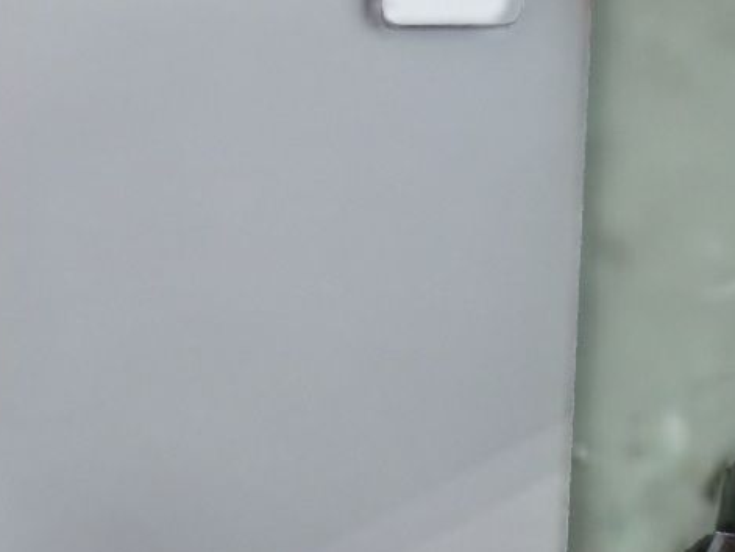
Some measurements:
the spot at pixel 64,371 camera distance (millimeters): 161
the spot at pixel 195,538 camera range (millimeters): 165
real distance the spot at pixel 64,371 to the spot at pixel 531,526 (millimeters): 50
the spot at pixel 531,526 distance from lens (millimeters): 168
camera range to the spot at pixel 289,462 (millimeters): 164
